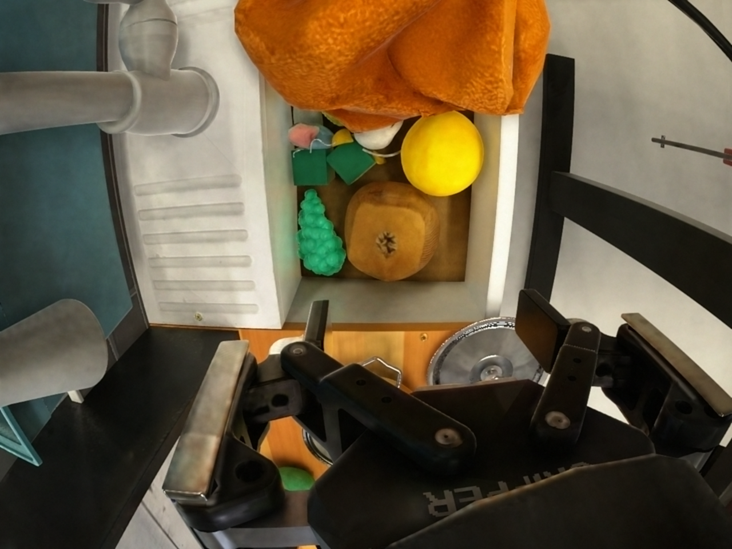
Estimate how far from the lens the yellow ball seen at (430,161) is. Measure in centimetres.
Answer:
About 24.0 centimetres.
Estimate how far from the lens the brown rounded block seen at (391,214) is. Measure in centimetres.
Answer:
About 26.4 centimetres.
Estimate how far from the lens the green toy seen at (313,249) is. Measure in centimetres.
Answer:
About 31.2 centimetres.
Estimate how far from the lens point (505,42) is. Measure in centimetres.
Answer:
About 17.4 centimetres.
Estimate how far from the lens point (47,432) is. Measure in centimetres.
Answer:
About 14.9 centimetres.
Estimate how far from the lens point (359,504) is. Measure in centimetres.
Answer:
About 6.2 centimetres.
